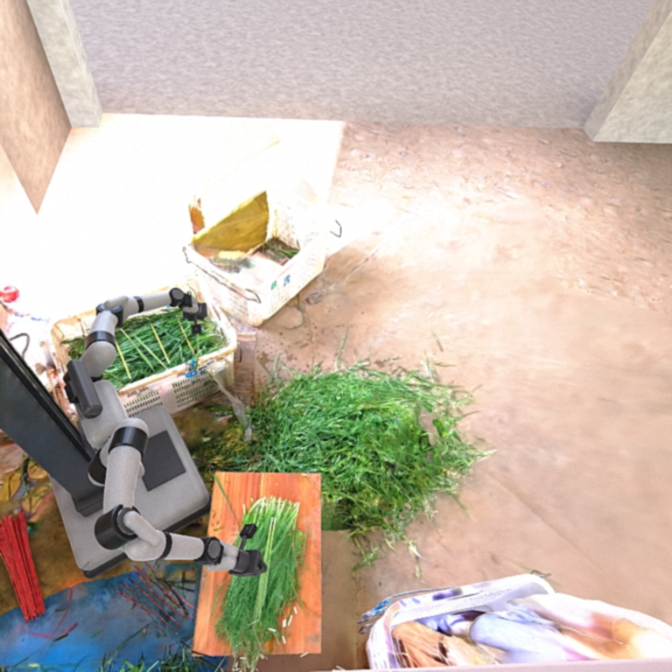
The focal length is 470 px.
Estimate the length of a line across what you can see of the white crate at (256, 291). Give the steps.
True size ≈ 56.7 cm
Edges: (230, 208), (300, 289)
Size in the image = √((300 − 230)² + (289 − 208)²) = 107 px
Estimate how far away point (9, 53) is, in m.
2.487
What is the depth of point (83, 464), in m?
1.444
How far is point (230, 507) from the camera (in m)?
1.632
